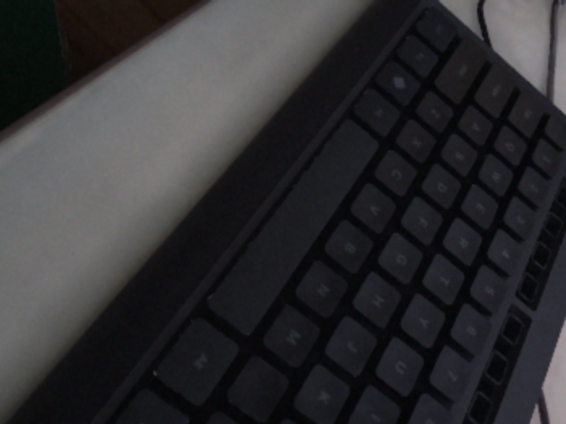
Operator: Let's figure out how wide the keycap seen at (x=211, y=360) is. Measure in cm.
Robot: 1.8
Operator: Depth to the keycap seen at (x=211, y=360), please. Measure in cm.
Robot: 12.0
